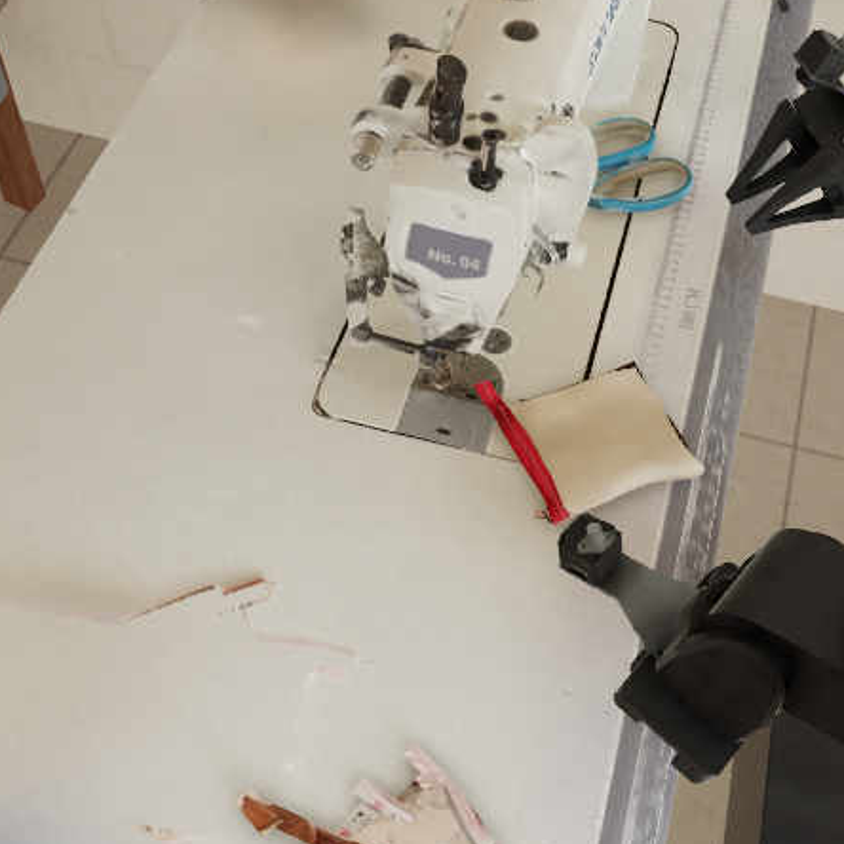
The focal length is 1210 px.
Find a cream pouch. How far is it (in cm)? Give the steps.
Pixel: (632, 428)
Edges: (515, 454), (661, 404)
Size in the image = √((661 − 515)² + (454 − 404)²) = 154 px
Actual size ≈ 11.6 cm
Distance = focal length × actual size / size in the image = 1210 × 11.6 / 154 = 91.1 cm
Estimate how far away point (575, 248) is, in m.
0.781
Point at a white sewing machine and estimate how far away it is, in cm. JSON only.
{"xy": [493, 230], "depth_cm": 68.1}
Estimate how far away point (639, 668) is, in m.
0.617
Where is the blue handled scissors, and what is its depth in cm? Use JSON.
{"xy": [641, 206], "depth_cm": 98.1}
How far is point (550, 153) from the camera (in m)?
0.696
